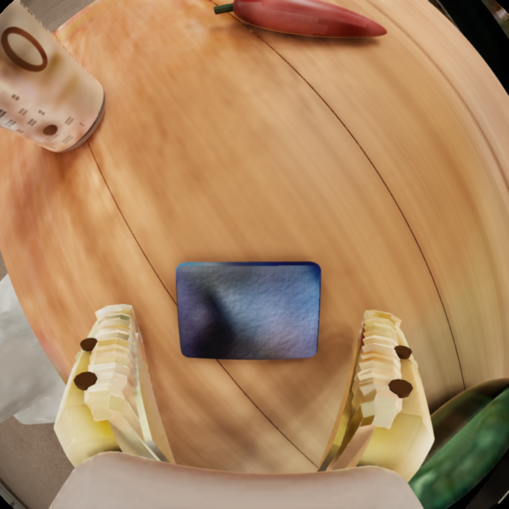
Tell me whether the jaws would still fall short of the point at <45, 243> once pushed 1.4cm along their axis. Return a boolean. True
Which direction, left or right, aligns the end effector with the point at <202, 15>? Left.
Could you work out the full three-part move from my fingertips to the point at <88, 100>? Left: 10.8cm, up: 13.5cm and forward: 3.3cm.
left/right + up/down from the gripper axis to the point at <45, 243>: Left: 16.2cm and up: 3.6cm.
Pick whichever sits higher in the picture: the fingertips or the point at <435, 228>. The point at <435, 228>.
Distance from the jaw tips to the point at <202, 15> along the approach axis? About 9.6cm.
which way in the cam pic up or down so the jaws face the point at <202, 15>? Up.
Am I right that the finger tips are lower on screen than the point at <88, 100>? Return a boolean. True.
